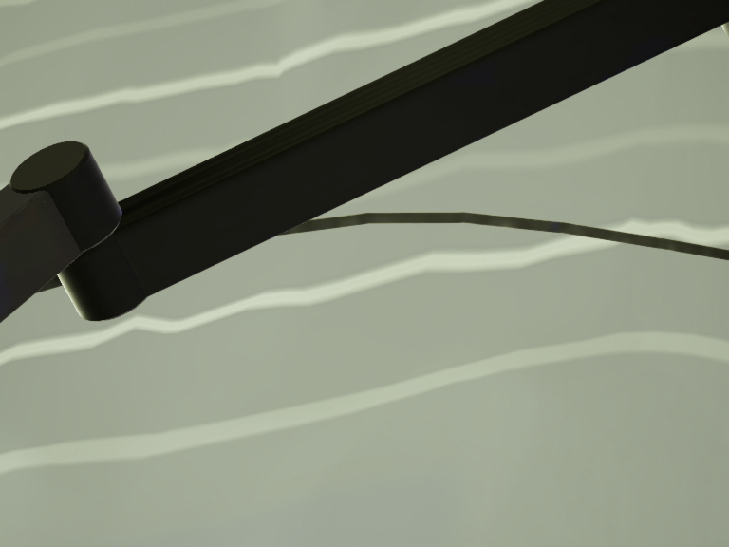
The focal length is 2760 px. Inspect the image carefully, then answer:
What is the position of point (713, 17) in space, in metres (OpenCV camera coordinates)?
(0.104, -0.076, 0.820)

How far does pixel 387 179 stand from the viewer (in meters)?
0.822

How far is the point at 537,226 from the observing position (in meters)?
0.931

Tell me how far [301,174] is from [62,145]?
7.1cm

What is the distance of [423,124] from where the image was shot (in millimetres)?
817

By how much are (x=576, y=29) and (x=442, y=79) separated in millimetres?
42

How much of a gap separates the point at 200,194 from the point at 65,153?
1.63 inches

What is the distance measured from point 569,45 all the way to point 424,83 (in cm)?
4.4

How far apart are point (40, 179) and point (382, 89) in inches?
4.11

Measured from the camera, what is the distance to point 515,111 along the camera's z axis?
82.1cm

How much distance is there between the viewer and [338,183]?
2.689 ft

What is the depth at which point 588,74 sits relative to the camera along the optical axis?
32.29 inches

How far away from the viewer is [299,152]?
0.812m

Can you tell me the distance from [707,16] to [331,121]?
11.6 centimetres

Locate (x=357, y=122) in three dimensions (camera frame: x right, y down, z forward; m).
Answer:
(-0.002, -0.045, 0.812)

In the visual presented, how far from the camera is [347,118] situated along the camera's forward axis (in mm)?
814

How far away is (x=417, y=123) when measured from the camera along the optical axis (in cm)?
81.6

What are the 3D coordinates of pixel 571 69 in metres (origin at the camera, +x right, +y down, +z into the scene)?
(0.061, -0.060, 0.818)
